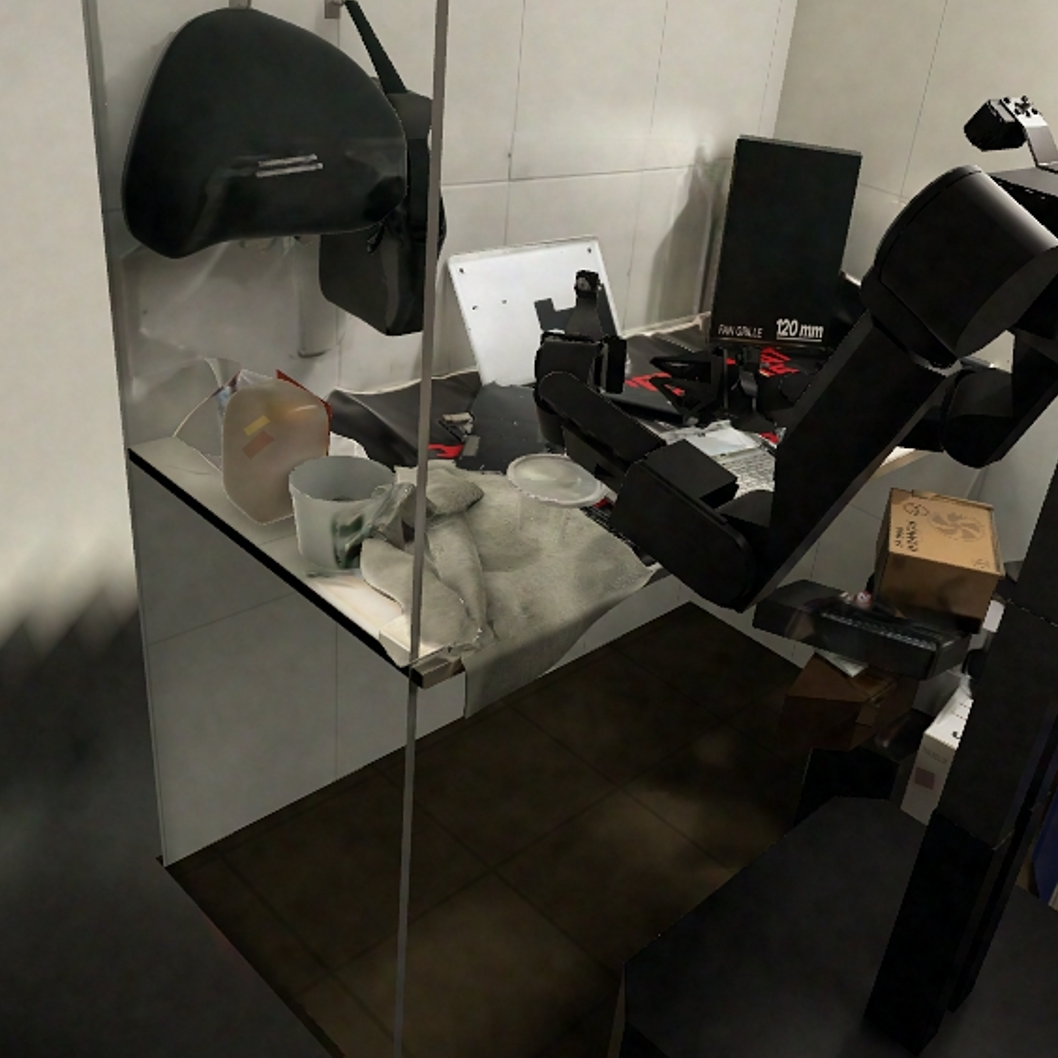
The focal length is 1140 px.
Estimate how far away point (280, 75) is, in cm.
124.0
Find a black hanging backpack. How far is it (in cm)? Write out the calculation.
Pixel: (254, 89)
Opposite edges: (129, 141), (393, 110)
Size in pixels = sqrt((393 - 129)^2 + (141 - 110)^2) = 266 px
Real size: about 29.3 cm
Distance = focal length * real size / size in pixels = 1140 * 29.3 / 266 = 125.6 cm
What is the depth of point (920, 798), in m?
1.874
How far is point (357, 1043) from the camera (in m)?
1.583
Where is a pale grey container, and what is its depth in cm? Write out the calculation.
Pixel: (321, 543)
Opposite edges: (294, 513), (380, 513)
Size in pixels = 380 - 294 = 86 px
Real size: about 9.2 cm
Distance = focal length * real size / size in pixels = 1140 * 9.2 / 86 = 122.0 cm
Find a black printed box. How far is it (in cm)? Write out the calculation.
Pixel: (764, 306)
Opposite edges: (769, 346), (800, 142)
Size in pixels = sqrt((800 - 769)^2 + (346 - 142)^2) = 206 px
Real size: about 36.3 cm
Distance = focal length * real size / size in pixels = 1140 * 36.3 / 206 = 200.9 cm
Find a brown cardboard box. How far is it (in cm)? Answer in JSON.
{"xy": [938, 563], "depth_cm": 180.4}
